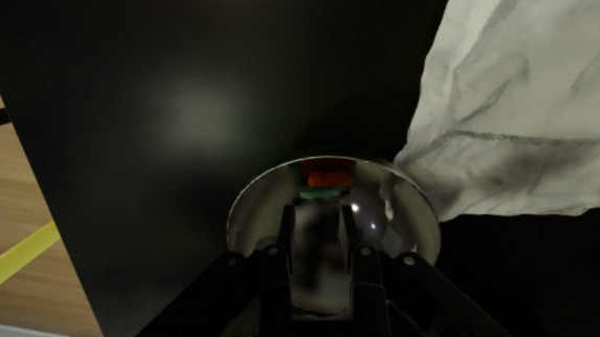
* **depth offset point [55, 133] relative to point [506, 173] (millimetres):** 35
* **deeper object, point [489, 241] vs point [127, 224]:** point [127, 224]
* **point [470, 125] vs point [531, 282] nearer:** point [470, 125]
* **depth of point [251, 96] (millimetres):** 168
